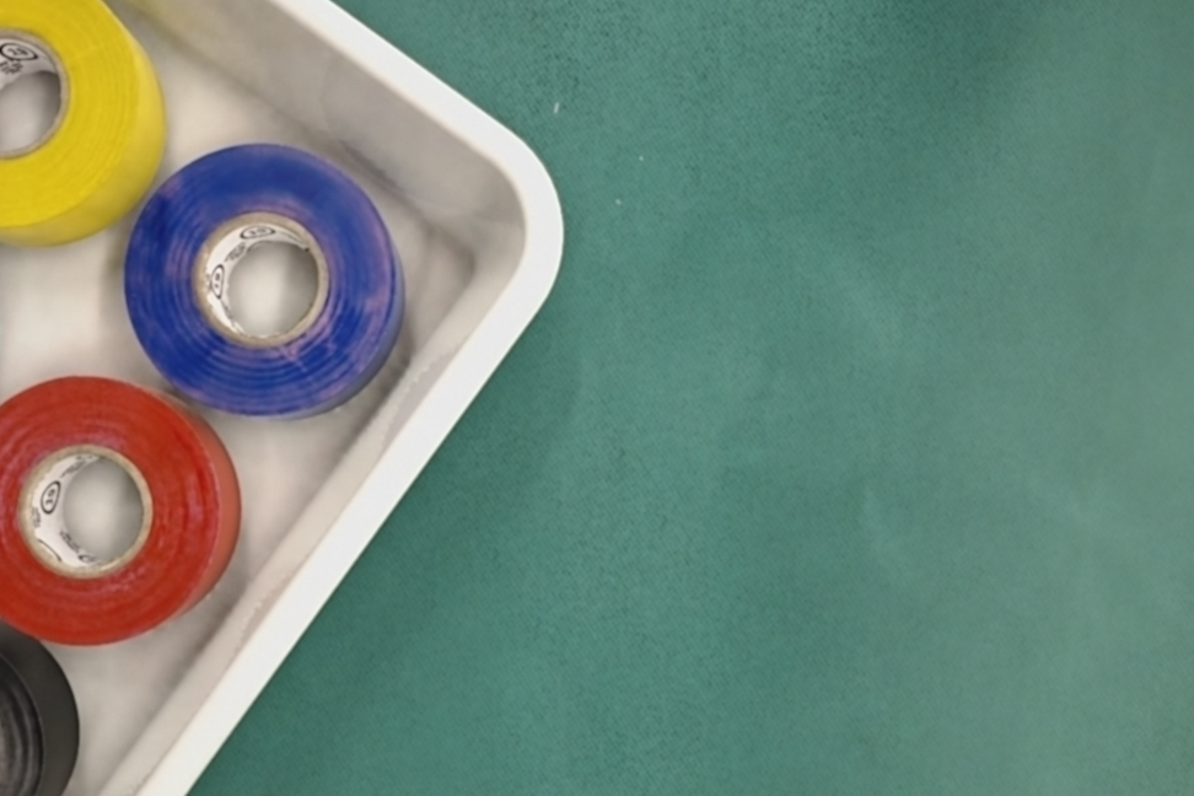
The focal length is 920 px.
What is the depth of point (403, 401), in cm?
24.9
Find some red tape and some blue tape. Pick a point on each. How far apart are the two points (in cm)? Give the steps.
Red tape: at (4, 467), depth ≈ 25.2 cm
Blue tape: at (251, 191), depth ≈ 25.3 cm
Difference in the image plane ≈ 10.2 cm
Depth difference = 25.3 - 25.2 = 0.1 cm
Distance = √(difference in the image plane² + depth difference²) = √(10.2² + 0.1²) = 10.2 cm
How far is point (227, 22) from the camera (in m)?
0.250
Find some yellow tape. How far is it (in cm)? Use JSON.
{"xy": [90, 165], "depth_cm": 25.2}
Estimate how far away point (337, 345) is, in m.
0.253
